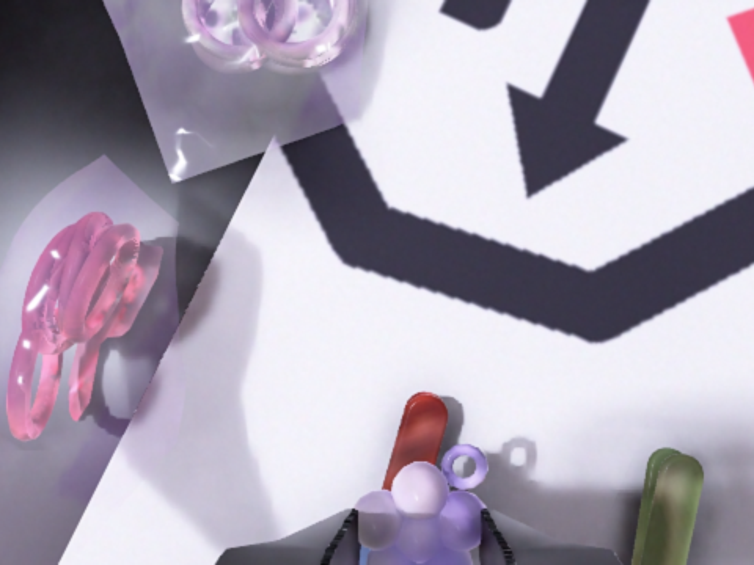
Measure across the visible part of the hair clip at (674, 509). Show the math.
True span ≈ 1.1 cm
Opposite edges: (641, 504), (695, 513)
Span in pixels = √((695 − 641)² + (513 − 504)²) = 55 px
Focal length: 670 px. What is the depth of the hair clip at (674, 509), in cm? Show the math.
Distance = focal length × true span ÷ span in pixels = 670 × 1.1 ÷ 55 = 13.4 cm
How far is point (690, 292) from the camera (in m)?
0.15
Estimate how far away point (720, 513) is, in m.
0.14
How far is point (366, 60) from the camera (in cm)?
14.9
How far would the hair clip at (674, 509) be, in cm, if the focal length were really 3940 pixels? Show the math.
Distance = focal length × true span ÷ span in pixels = 3940 × 1.1 ÷ 55 = 78.8 cm
